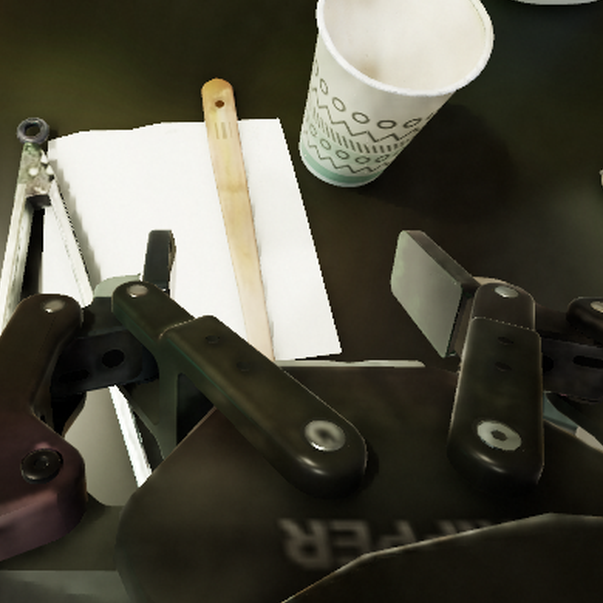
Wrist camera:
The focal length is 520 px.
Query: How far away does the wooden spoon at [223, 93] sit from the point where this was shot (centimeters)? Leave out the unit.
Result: 34.9
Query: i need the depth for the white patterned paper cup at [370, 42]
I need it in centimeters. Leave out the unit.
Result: 31.4
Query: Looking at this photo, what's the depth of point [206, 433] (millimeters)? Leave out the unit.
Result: 88
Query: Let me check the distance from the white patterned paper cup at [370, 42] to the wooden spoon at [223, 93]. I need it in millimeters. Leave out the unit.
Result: 103
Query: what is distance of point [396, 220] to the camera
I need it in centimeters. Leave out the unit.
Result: 35.1
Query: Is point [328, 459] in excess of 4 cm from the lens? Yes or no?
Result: Yes.
